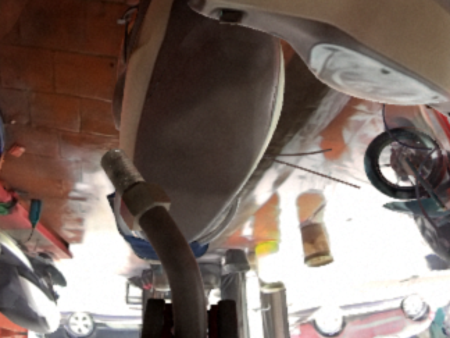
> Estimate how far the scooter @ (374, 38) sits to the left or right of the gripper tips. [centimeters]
right: 13.6 centimeters
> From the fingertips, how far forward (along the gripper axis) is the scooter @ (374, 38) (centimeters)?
21.3 centimeters
